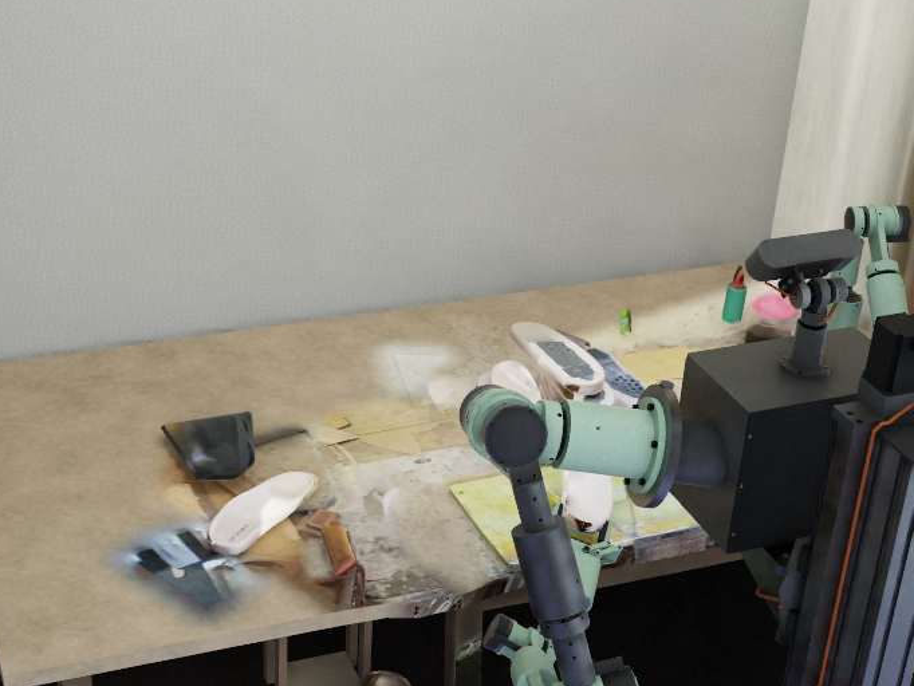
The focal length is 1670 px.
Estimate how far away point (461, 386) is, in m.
3.356
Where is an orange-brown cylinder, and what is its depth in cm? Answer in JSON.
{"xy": [342, 552], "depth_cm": 278.1}
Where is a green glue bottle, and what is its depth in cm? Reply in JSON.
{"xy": [735, 291], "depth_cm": 358.6}
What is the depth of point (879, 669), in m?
2.167
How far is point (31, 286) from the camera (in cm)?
336.0
